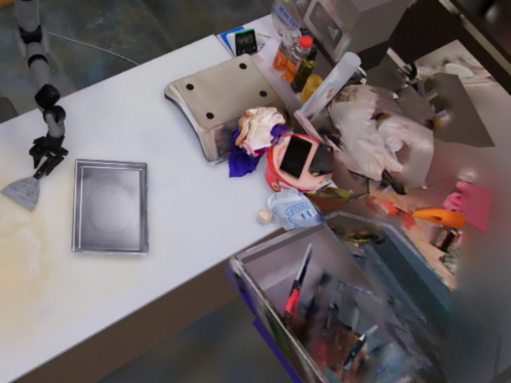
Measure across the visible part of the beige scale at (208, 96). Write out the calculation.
True size: about 33.9 cm
Opposite edges: (189, 125), (273, 88)
Apparent size = sqrt((273 - 189)^2 + (125 - 88)^2) = 92 px
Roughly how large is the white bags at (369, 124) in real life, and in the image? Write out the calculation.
True size: about 44.0 cm
Opposite edges: (337, 95), (425, 176)
Apparent size = sqrt((425 - 337)^2 + (176 - 95)^2) = 120 px
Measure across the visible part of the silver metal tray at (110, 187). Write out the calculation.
True size: about 24.2 cm
Opposite edges: (73, 205), (148, 208)
Apparent size = sqrt((148 - 73)^2 + (208 - 205)^2) = 75 px
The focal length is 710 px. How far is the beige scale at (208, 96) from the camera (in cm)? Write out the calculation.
Depth = focal length * true size / apparent size = 710 * 33.9 / 92 = 261.6 cm
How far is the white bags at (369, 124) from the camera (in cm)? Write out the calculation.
Depth = focal length * true size / apparent size = 710 * 44.0 / 120 = 260.3 cm
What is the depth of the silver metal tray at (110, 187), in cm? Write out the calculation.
Depth = focal length * true size / apparent size = 710 * 24.2 / 75 = 229.1 cm
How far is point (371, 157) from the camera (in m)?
2.573
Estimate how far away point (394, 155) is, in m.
2.552
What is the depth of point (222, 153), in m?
2.484
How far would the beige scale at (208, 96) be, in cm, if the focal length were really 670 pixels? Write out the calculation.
Depth = focal length * true size / apparent size = 670 * 33.9 / 92 = 246.9 cm
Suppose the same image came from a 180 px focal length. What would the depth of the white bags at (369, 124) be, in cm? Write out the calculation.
Depth = focal length * true size / apparent size = 180 * 44.0 / 120 = 66.0 cm
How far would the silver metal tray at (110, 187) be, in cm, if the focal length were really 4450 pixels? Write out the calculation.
Depth = focal length * true size / apparent size = 4450 * 24.2 / 75 = 1435.9 cm
